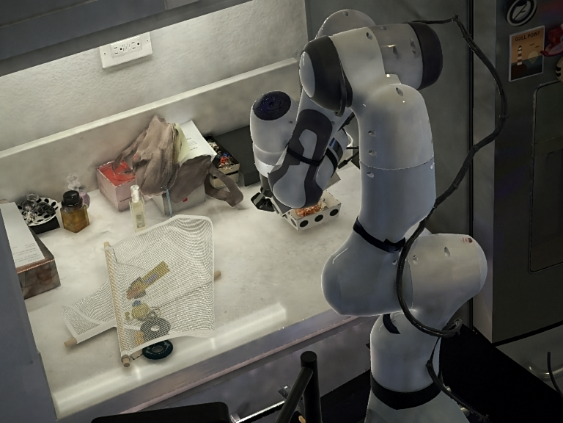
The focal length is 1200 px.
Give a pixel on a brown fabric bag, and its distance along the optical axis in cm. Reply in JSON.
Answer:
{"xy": [168, 176], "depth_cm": 245.9}

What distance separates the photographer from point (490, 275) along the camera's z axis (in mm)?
2291

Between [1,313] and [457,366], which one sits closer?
[1,313]

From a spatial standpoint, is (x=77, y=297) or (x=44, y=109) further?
(x=44, y=109)

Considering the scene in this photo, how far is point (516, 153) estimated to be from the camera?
7.017 feet

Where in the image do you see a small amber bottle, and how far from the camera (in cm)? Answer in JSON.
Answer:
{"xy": [75, 225], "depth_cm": 248.5}

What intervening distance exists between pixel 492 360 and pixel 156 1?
35.39 inches

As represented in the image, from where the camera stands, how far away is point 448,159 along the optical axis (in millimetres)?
2284

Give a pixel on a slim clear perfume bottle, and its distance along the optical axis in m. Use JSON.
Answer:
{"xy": [141, 221], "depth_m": 2.445}

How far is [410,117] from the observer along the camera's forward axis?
1.708 m

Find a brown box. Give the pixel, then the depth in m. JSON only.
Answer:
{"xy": [37, 283], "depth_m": 2.319}

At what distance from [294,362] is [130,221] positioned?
491mm

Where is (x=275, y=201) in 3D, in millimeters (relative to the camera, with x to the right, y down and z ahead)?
(-12, -18, 2231)

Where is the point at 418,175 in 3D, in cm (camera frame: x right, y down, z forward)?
(19.9, -5.1, 173.8)

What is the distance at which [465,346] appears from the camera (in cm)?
227.0

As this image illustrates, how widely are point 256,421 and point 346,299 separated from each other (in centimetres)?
59.7

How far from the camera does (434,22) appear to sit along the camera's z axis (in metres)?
1.849

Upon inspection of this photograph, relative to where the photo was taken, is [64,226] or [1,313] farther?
[64,226]

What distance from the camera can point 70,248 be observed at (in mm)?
2451

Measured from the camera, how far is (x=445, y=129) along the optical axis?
7.397 feet

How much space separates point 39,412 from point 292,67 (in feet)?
3.621
